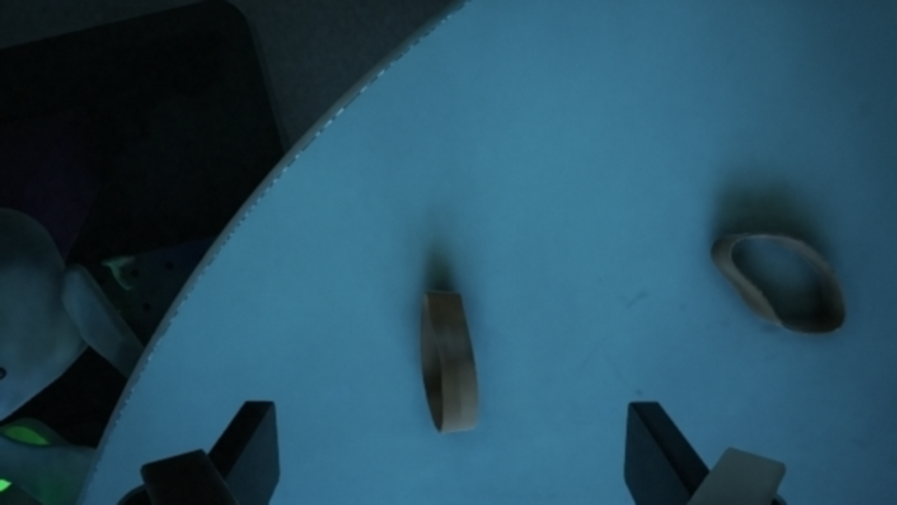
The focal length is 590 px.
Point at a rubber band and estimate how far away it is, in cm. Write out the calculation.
Position in the image: (454, 392)
Edge pixels: (438, 291), (457, 430)
Size in pixels = √((457 - 438)² + (430 - 291)²) = 140 px
True size ≈ 4.9 cm
Depth = focal length · true size / size in pixels = 590 · 4.9 / 140 = 20.6 cm
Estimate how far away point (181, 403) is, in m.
0.233
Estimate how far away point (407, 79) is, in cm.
21.0
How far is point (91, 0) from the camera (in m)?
1.228
